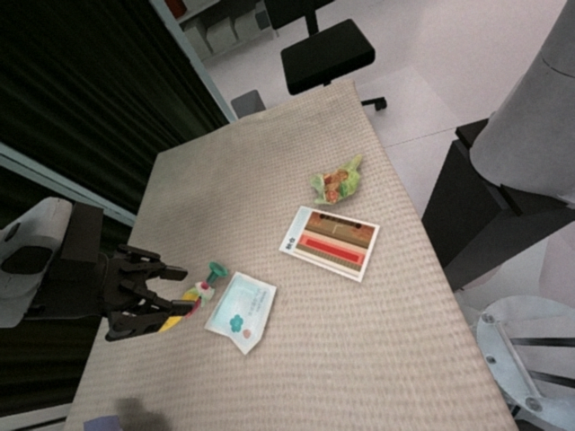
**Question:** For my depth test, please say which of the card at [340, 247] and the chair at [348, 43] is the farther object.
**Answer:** the chair

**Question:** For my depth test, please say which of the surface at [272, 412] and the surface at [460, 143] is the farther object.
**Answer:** the surface at [460, 143]

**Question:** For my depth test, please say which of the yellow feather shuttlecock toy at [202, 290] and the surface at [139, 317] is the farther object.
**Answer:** the yellow feather shuttlecock toy at [202, 290]

